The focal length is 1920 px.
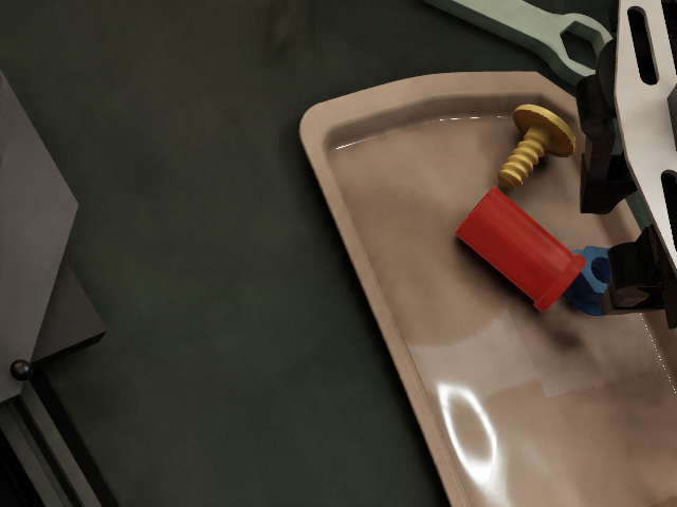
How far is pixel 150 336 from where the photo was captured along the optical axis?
0.765m

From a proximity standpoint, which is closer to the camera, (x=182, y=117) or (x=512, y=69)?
(x=182, y=117)

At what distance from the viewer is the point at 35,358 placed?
0.710m

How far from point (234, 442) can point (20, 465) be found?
9.6cm

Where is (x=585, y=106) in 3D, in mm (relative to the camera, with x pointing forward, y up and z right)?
(795, 61, 102)

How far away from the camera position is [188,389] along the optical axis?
76.2cm

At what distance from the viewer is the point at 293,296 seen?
2.631ft

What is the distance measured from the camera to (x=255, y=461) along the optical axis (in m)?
0.759

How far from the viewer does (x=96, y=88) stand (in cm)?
80.9

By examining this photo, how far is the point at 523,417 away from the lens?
81.6 centimetres

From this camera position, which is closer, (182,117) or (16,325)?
(16,325)

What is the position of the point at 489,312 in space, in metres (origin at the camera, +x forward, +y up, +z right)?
(0.835, -0.025, 0.065)

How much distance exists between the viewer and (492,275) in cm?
84.5

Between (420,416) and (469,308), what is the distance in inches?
2.64

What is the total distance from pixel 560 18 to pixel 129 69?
0.224 m

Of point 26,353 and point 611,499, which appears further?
point 611,499

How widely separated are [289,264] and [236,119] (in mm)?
71
